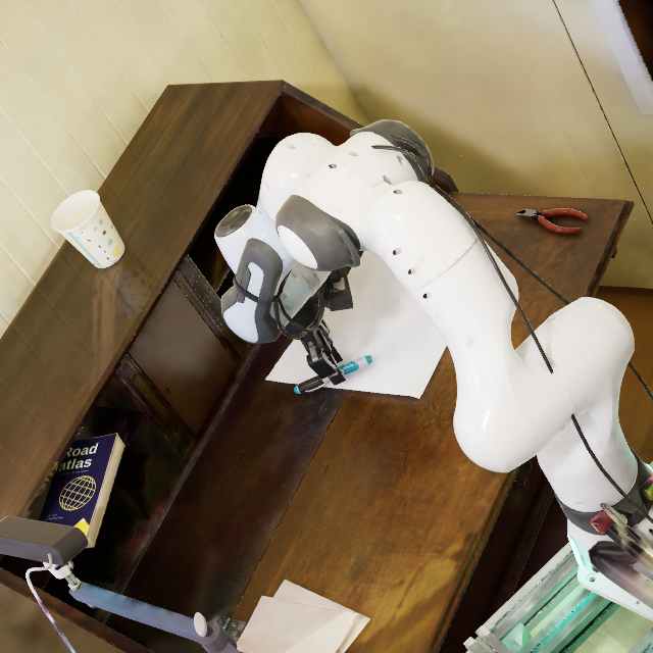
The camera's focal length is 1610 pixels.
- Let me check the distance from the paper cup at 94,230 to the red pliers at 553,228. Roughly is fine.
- 0.7 meters.
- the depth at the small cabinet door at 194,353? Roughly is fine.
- 2.6 meters.
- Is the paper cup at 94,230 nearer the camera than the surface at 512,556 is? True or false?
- True.
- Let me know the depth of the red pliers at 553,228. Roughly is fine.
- 2.6 meters.
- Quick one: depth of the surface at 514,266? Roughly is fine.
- 2.6 meters.
